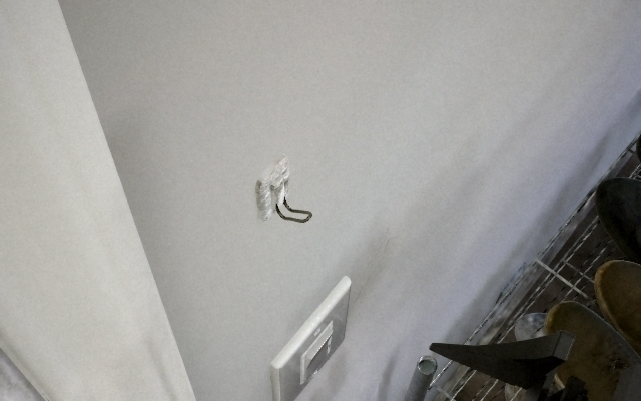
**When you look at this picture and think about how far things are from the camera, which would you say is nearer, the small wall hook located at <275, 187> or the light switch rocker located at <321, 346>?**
The nearer to the camera, of the small wall hook located at <275, 187> and the light switch rocker located at <321, 346>, is the small wall hook.

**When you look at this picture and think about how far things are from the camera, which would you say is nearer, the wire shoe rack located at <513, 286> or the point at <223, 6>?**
The nearer to the camera, of the wire shoe rack located at <513, 286> and the point at <223, 6>, is the point at <223, 6>.

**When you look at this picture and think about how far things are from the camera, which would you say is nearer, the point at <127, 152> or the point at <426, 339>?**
The nearer to the camera, of the point at <127, 152> and the point at <426, 339>, is the point at <127, 152>.

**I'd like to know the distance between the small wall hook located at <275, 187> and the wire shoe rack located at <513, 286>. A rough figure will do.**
The wire shoe rack located at <513, 286> lies at a distance from the small wall hook located at <275, 187> of about 1.1 meters.

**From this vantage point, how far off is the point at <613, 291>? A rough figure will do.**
By my estimate, the point at <613, 291> is 1.4 meters from the camera.

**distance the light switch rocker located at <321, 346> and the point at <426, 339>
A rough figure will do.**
The vector from the light switch rocker located at <321, 346> to the point at <426, 339> has a length of 0.6 meters.

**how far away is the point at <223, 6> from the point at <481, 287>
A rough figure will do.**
From the point at <481, 287> to the point at <223, 6> it is 1.2 meters.

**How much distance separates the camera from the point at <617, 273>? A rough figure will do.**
The photo places the point at <617, 273> at a depth of 1.4 meters.

